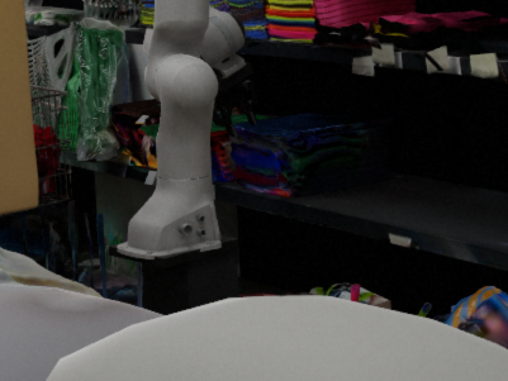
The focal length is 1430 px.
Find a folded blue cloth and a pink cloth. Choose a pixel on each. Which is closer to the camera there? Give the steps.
Folded blue cloth: pixel (307, 128), depth ≈ 339.6 cm
Pink cloth: pixel (407, 24), depth ≈ 300.0 cm
Comparison: 300.0 < 339.6
Closer to the camera: pink cloth
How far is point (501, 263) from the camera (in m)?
2.789
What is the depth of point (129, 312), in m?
2.042
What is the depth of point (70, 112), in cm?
397.3
